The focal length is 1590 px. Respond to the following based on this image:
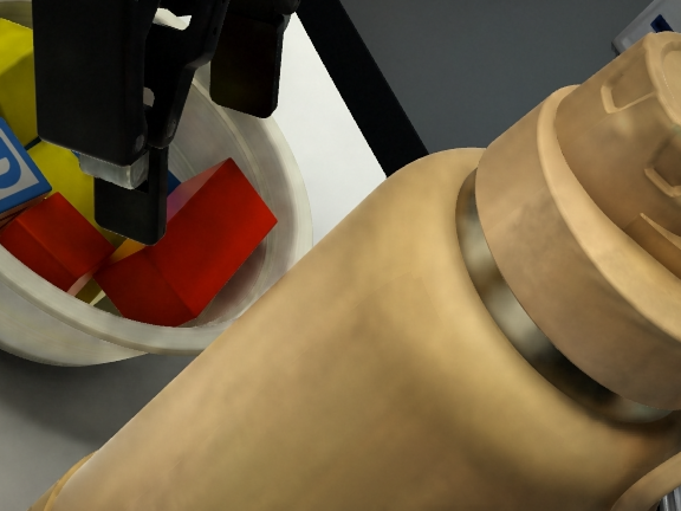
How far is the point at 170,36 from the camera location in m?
0.43

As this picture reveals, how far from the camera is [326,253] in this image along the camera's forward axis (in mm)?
351

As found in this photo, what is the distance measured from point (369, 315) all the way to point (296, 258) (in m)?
0.20

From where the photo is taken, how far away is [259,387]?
1.160 feet

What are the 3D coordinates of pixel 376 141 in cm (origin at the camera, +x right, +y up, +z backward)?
(4.7, 15.0, -208.9)

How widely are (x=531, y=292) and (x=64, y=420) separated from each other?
0.24 metres

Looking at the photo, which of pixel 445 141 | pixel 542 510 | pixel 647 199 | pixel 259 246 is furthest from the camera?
pixel 445 141

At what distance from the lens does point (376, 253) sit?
0.33 m

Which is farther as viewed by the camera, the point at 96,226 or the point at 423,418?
the point at 96,226

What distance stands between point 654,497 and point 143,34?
0.17 m

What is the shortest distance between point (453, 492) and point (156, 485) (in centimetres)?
8.4

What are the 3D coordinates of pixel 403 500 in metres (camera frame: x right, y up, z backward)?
(0.013, -0.051, -0.334)

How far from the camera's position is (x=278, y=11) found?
0.50 meters

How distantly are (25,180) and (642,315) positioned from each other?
0.25 metres

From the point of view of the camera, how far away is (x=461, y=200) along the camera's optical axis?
33.5cm

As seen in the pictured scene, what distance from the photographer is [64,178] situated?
523 millimetres

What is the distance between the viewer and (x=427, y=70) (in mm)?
2034

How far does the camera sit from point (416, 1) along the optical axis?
80.24 inches

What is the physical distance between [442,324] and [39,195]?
21.1 centimetres

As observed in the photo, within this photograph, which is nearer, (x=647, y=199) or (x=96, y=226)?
(x=647, y=199)

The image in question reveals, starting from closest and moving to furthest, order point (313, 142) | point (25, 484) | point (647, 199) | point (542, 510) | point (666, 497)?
point (647, 199)
point (542, 510)
point (25, 484)
point (666, 497)
point (313, 142)

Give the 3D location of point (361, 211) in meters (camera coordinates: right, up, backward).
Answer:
(0.005, 0.010, -0.349)
